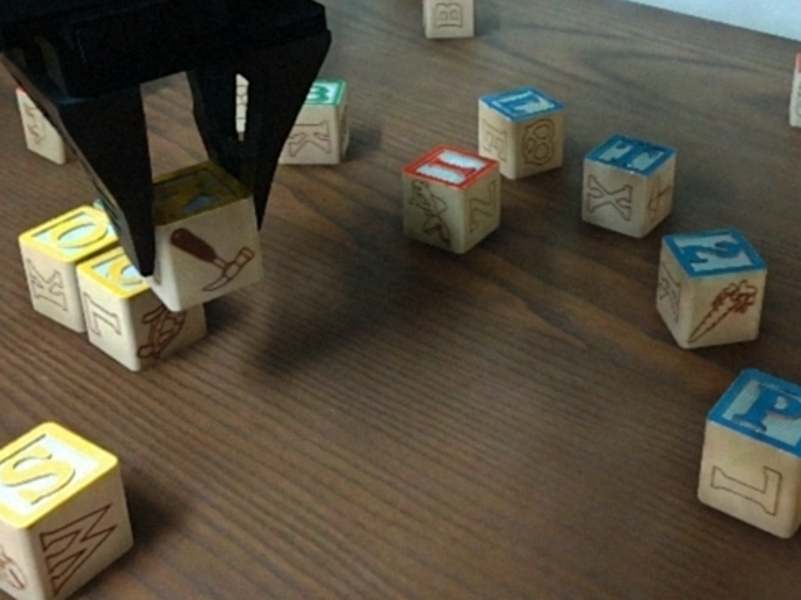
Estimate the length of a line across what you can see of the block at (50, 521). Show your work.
True span ≈ 4.2 cm
Endpoints: (5, 448), (88, 581)
Span in the image = √((88 - 5)² + (581 - 448)²) = 157 px
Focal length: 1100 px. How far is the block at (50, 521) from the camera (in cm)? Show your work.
Depth = focal length × true span / span in the image = 1100 × 4.2 / 157 = 29.4 cm
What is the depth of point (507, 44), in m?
0.666
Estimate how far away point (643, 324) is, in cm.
40.6
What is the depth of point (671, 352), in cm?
39.1
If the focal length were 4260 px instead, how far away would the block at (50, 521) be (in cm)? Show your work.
Depth = focal length × true span / span in the image = 4260 × 4.2 / 157 = 114.0 cm
